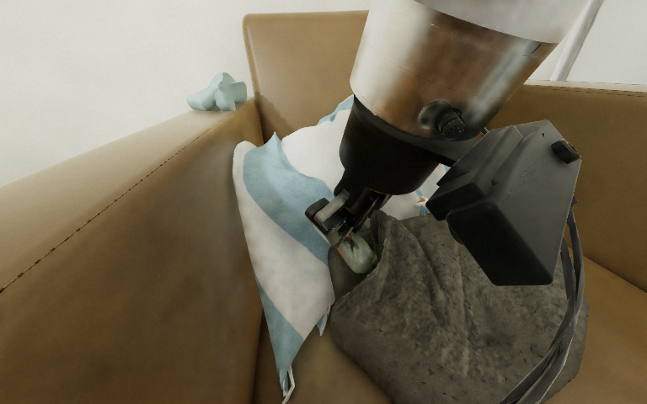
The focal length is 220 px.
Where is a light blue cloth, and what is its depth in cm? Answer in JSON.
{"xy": [226, 98], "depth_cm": 31.4}
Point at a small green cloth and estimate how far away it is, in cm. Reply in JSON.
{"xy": [350, 246], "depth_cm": 25.7}
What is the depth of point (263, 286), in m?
0.22
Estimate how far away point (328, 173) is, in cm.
24.9
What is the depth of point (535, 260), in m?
0.08
